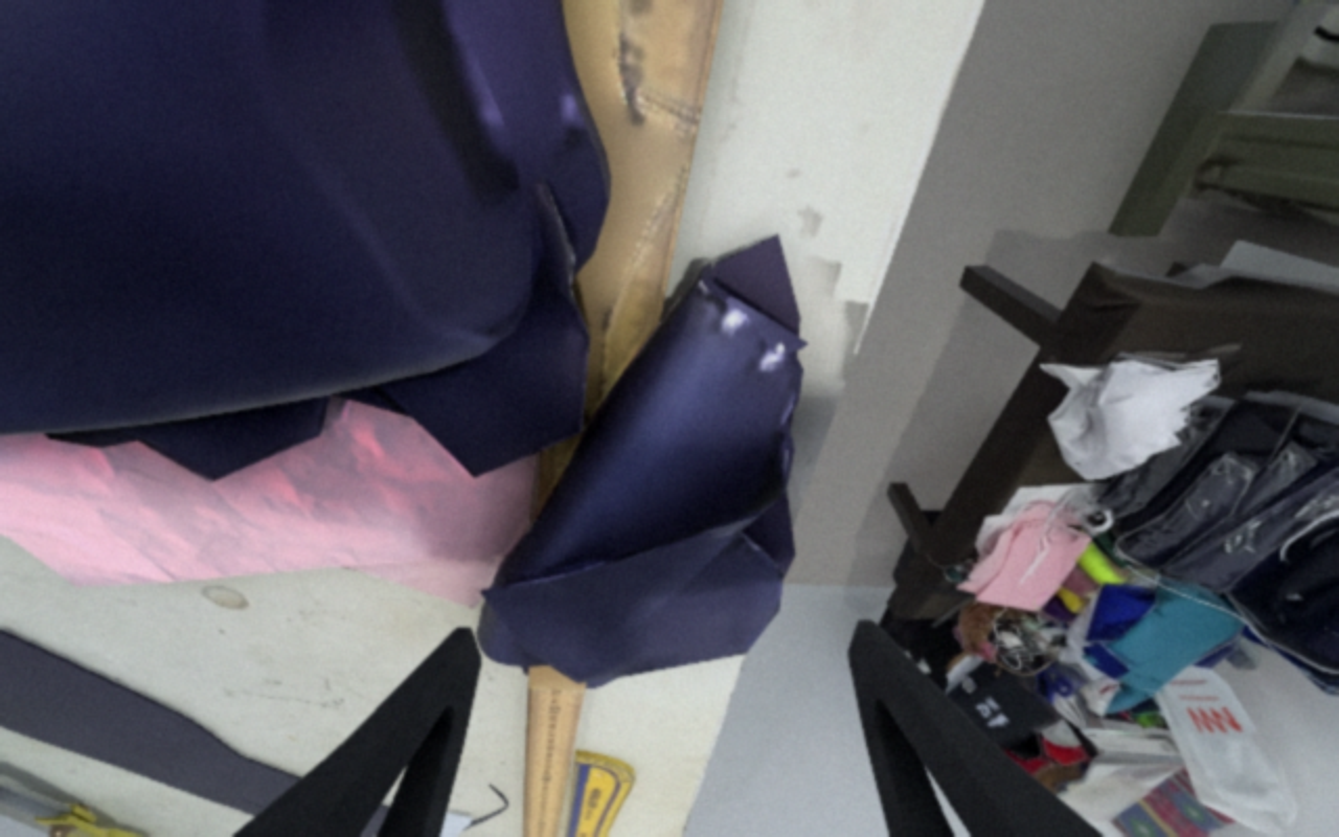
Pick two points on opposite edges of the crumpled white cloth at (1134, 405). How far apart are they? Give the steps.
True size: about 18.8 cm
Opposite edges: (1128, 353), (1142, 462)
Size in pixels = sqrt((1142 - 1128)^2 + (462 - 353)^2) = 110 px
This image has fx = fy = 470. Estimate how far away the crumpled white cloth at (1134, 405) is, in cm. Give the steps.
Depth = focal length * true size / size in pixels = 470 * 18.8 / 110 = 80.3 cm
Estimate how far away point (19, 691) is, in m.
0.25
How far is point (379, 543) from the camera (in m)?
0.17
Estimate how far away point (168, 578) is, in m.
0.18
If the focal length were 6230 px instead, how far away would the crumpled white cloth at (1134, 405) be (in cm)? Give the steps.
Depth = focal length * true size / size in pixels = 6230 * 18.8 / 110 = 1064.8 cm
